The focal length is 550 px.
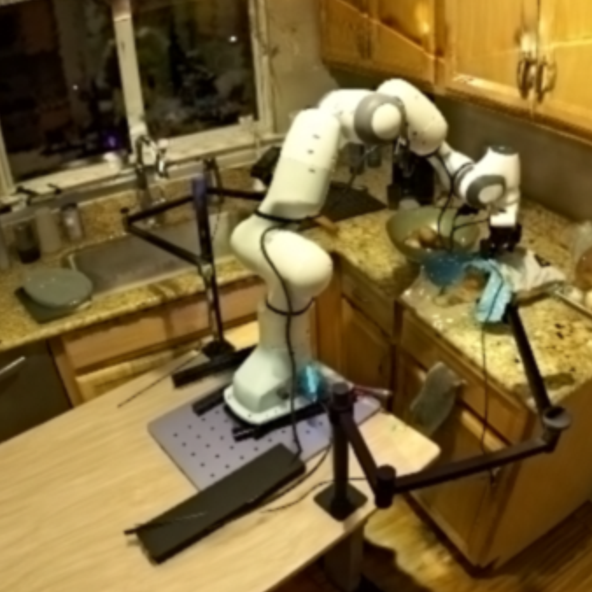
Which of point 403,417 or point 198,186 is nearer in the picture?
point 198,186

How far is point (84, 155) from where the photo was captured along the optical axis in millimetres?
1950

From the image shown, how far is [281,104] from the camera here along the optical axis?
7.108 feet

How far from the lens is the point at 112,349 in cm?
163.3

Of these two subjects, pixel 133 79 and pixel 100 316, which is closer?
pixel 100 316

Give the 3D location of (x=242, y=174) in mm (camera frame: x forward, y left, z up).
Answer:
(2218, 219, 498)

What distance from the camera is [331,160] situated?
3.361ft

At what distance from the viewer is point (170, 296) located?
63.43 inches

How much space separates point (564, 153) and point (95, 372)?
164.9cm

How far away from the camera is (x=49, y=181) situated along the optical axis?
190.9cm

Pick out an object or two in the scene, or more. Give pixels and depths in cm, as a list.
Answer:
- cabinet door (493, 0): 124.9 cm

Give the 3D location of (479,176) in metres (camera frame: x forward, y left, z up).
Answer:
(1.233, -0.433, 0.279)

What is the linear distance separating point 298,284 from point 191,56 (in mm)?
1384

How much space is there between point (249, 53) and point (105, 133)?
26.11 inches

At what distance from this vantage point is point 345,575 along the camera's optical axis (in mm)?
1500

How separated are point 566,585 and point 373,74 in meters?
1.944

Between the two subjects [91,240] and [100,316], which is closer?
[100,316]

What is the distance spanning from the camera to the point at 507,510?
4.657ft
